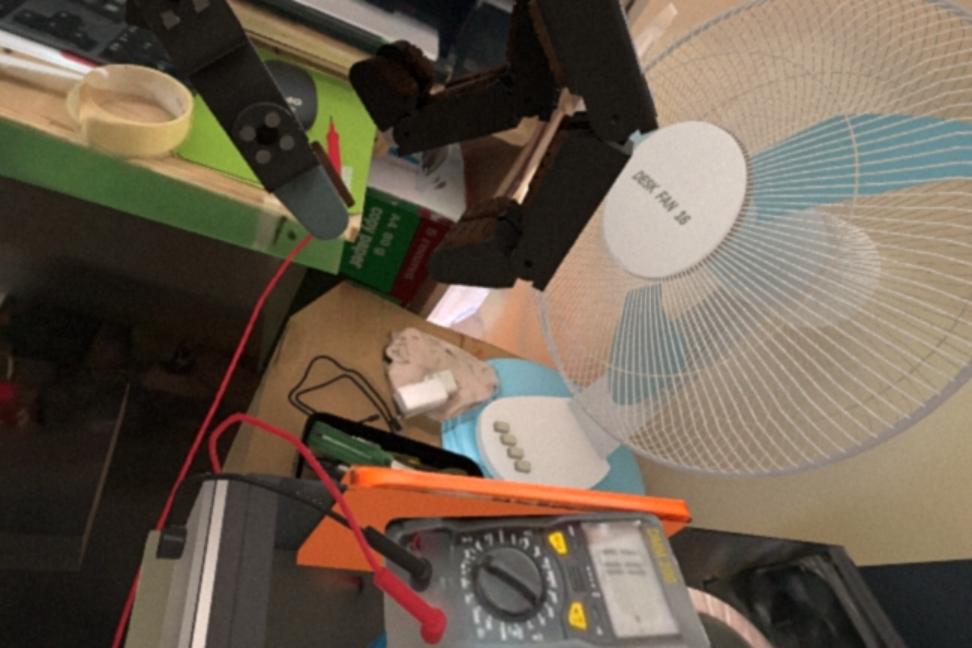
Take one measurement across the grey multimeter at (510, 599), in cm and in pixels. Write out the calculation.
Physical size ≈ 13.8 cm
Endpoints: (384, 602), (689, 595)
Size in the image = √((689 − 384)² + (602 − 595)²) = 305 px
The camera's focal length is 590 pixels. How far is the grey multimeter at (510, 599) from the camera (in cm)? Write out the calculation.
Depth = focal length × physical size ÷ size in the image = 590 × 13.8 ÷ 305 = 26.7 cm
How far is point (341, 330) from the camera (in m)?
0.724
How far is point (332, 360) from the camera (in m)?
0.684
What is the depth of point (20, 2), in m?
0.486
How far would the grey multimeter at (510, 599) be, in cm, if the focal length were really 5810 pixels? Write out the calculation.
Depth = focal length × physical size ÷ size in the image = 5810 × 13.8 ÷ 305 = 262.9 cm
